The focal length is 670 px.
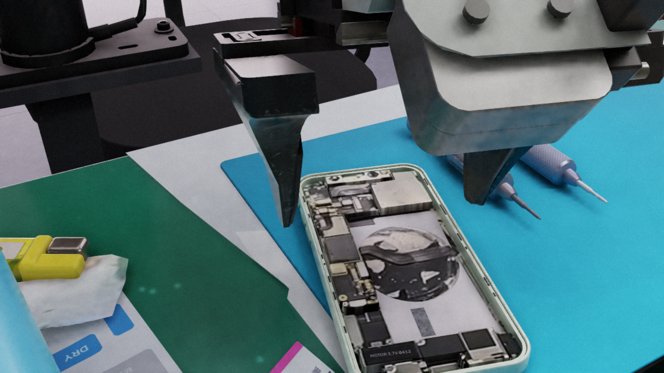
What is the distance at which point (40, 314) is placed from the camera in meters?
0.276

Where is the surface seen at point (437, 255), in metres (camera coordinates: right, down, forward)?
(0.049, 0.032, 0.312)

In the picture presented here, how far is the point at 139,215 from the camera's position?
0.347 meters

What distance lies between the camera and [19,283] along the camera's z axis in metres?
0.297

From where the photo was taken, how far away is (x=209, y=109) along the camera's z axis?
1.016m

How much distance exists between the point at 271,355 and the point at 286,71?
125 millimetres

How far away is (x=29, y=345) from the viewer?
0.165 meters

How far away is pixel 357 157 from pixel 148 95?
29.36 inches

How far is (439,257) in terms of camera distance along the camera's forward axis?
0.311 m

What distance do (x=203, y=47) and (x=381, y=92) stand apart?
2.712ft

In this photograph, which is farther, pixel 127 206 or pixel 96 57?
pixel 96 57

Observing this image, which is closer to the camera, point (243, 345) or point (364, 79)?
point (243, 345)

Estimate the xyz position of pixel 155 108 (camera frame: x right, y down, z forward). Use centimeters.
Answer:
(-26.9, -12.0, 102.1)

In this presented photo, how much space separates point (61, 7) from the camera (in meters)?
0.468

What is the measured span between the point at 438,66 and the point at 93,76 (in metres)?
0.401

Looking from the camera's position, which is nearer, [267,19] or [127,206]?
[127,206]

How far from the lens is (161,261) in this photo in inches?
12.44
